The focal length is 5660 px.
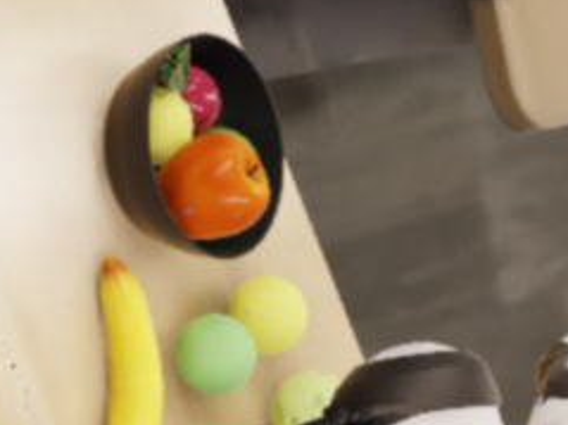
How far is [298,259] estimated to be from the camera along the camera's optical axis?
4.402 m

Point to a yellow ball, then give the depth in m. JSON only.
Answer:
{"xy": [262, 300], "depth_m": 4.283}

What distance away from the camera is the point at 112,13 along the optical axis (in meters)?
4.243

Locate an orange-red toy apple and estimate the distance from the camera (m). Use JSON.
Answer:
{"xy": [215, 191], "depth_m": 4.154}

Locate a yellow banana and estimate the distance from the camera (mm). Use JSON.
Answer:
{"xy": [141, 404], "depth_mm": 4159}

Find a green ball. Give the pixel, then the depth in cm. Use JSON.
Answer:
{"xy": [215, 347], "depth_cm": 421.9}

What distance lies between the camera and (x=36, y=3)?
13.674 feet

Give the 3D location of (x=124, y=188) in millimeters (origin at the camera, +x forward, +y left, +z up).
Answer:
(4181, 118, 18)

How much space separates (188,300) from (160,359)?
0.061 m

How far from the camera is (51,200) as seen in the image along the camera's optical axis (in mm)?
4155

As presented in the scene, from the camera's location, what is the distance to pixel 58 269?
415.3 cm

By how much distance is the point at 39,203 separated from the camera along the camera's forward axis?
414.3cm

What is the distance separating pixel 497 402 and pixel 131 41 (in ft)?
2.435

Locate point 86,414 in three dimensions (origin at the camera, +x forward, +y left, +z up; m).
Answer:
(4.161, 0.145, -0.148)

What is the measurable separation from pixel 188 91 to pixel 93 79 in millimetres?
71

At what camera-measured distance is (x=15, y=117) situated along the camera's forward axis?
413.2 centimetres

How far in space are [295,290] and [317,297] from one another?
118mm

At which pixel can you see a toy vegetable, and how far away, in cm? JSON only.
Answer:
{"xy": [174, 65], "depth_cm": 416.6}

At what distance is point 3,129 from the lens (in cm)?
411.9
